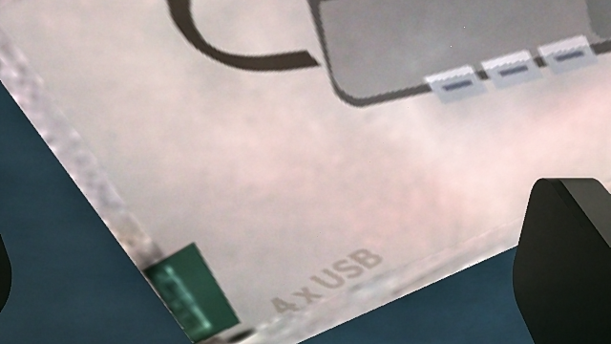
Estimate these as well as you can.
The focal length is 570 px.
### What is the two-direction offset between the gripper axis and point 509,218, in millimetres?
Right 55 millimetres; down 28 millimetres.

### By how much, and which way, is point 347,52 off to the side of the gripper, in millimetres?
Right 15 millimetres.

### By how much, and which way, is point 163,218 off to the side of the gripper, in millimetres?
Left 26 millimetres.

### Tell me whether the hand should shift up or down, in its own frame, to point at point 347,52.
Up.

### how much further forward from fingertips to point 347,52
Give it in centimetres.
Roughly 4.2 centimetres.

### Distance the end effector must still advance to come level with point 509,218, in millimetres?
Roughly 39 millimetres.

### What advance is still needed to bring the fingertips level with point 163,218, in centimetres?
Roughly 3.5 centimetres.

